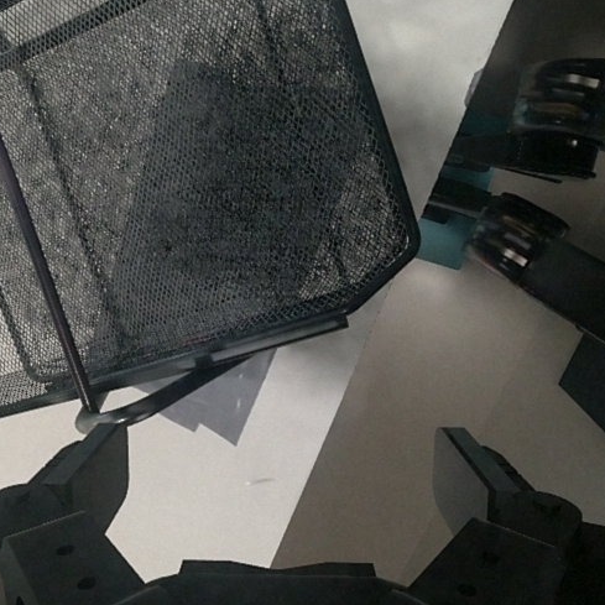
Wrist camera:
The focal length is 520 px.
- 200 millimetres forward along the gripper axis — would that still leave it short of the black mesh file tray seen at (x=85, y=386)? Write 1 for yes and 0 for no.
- 0
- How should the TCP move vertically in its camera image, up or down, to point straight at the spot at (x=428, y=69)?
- up
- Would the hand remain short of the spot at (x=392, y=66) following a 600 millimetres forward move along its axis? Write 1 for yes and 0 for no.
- 0
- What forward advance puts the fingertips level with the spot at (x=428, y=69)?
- ~311 millimetres
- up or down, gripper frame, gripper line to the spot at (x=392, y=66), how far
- 199 millimetres up
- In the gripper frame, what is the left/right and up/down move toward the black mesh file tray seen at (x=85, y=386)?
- 101 millimetres left, 18 millimetres down
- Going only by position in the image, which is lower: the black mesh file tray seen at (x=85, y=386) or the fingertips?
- the fingertips
